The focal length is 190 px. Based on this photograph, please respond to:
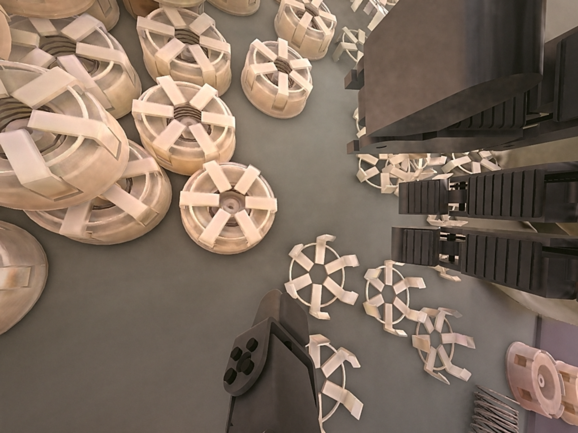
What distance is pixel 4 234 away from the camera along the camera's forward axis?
0.306ft

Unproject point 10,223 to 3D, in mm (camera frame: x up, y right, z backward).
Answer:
(-4, -147, -103)

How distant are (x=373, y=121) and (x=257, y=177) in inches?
3.81

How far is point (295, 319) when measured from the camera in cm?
8.7

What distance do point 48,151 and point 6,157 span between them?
1.3 cm

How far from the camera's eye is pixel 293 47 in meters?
0.203

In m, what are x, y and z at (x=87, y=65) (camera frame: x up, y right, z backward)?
(0.102, -0.135, -0.131)

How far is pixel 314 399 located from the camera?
7.1cm

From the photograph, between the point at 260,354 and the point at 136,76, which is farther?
the point at 136,76

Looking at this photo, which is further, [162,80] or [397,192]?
[397,192]

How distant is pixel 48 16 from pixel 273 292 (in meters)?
0.198

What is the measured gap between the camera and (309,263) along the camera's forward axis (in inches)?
6.22

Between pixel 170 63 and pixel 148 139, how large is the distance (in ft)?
0.204

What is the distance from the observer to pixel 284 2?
185 mm

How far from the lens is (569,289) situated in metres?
0.077

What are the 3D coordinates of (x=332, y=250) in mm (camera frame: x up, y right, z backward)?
(-29, 38, -168)

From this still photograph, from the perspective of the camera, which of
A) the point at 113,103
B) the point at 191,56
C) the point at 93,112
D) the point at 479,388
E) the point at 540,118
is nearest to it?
the point at 540,118

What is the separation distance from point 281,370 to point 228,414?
19 mm

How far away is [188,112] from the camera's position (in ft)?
0.470

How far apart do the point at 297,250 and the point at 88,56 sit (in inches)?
6.81

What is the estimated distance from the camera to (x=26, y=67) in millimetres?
82

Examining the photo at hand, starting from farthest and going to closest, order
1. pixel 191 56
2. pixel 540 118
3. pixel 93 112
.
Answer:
pixel 191 56
pixel 93 112
pixel 540 118
